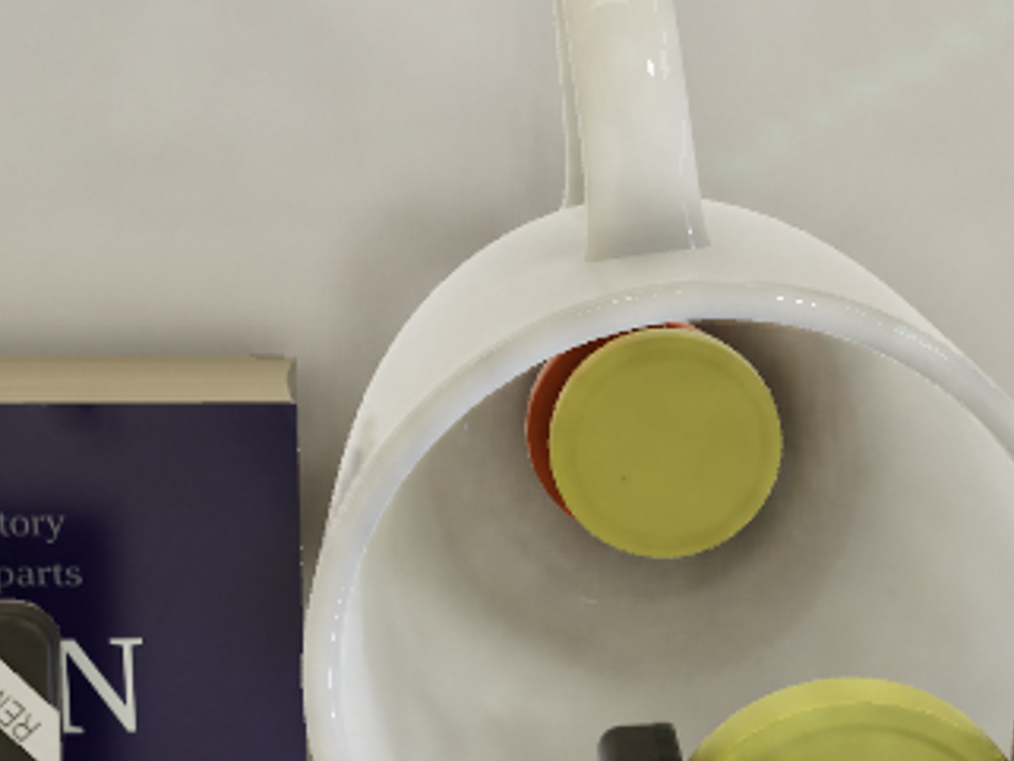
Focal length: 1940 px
Width-wise, the yellow token near (x=668, y=456) comes in at 1.3 inches.
